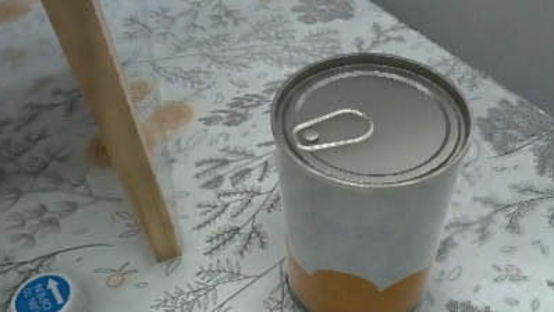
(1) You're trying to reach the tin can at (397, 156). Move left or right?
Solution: Right, I think.
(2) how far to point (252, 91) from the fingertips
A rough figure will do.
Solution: Around 27 cm to point (252, 91).
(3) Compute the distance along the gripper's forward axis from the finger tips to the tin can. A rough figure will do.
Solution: The tin can: 6 cm.
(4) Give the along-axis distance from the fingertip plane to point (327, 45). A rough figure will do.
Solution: Point (327, 45): 30 cm.
